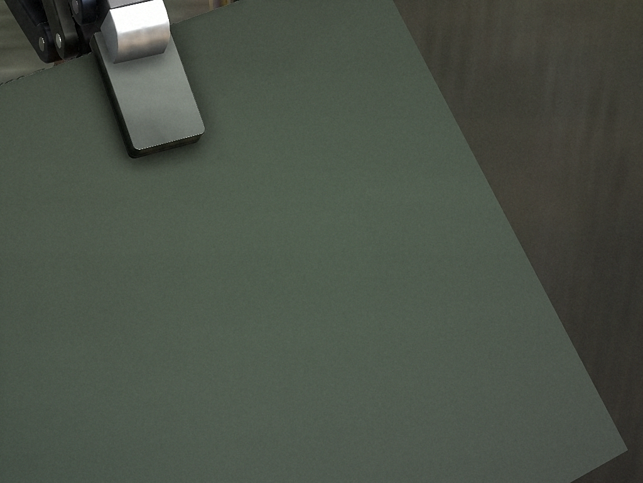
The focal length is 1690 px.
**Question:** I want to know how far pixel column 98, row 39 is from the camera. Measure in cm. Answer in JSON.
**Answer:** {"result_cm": 47.3}

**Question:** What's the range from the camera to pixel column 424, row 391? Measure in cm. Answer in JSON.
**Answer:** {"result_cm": 48.5}

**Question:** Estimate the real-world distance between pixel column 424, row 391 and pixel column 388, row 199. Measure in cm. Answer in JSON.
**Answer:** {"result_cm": 5.8}

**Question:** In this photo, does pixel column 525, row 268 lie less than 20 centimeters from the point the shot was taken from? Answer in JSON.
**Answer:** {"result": false}

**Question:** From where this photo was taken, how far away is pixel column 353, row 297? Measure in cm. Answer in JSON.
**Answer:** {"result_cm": 48.5}

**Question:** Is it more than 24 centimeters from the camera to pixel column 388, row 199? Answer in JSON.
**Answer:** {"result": true}

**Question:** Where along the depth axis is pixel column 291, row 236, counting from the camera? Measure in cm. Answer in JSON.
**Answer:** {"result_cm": 48.4}

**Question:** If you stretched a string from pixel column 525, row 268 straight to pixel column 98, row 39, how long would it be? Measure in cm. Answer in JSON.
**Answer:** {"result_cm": 14.4}

